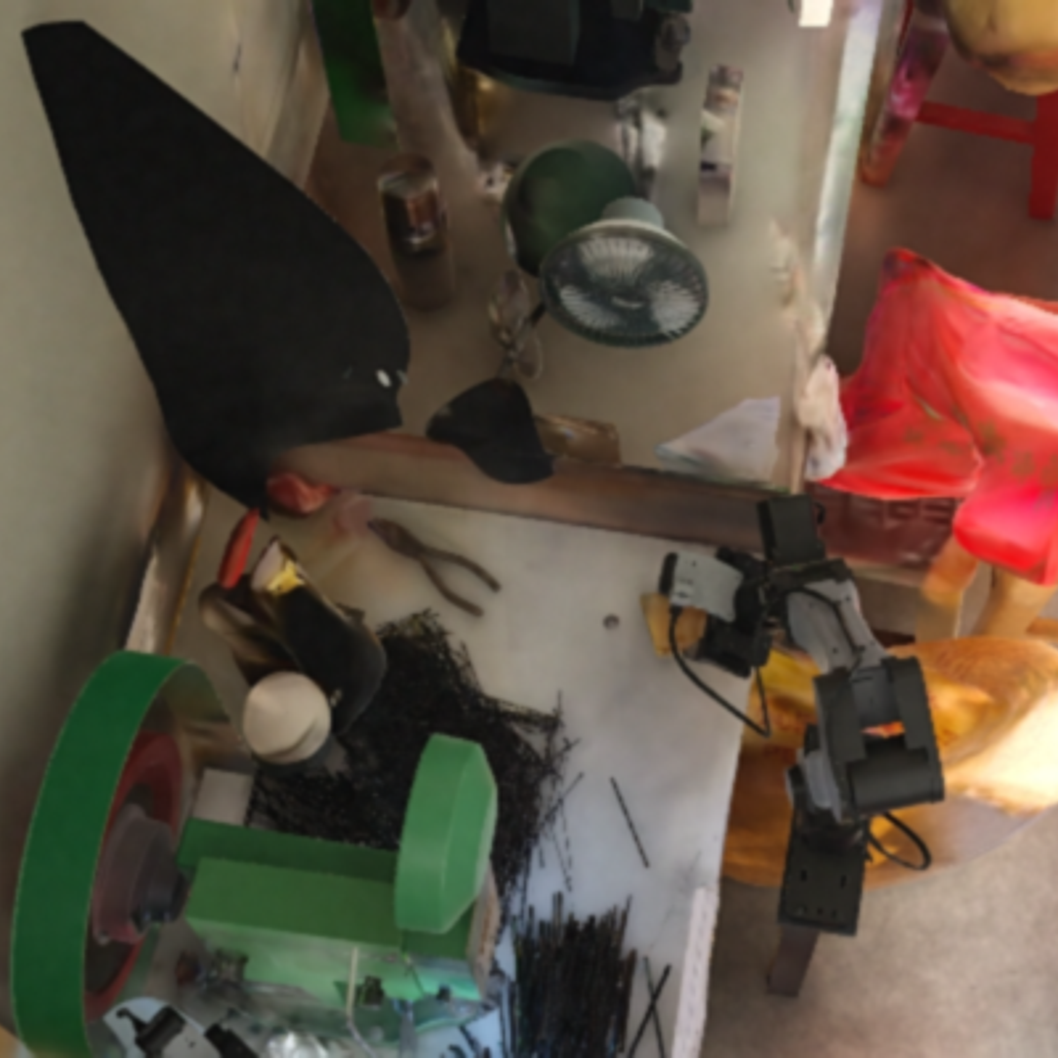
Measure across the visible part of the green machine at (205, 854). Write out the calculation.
Actual size ≈ 35.6 cm
Opposite edges: (24, 854), (489, 854)
Apparent size = 489 - 24 = 465 px
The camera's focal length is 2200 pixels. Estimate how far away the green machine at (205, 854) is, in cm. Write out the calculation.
Distance from the camera = focal length · actual size / apparent size = 2200 · 35.6 / 465 = 168.4 cm
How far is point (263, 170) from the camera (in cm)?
176.3
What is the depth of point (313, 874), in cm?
183.0
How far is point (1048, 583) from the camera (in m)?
2.41
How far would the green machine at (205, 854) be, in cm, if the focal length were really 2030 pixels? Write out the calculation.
Distance from the camera = focal length · actual size / apparent size = 2030 · 35.6 / 465 = 155.4 cm
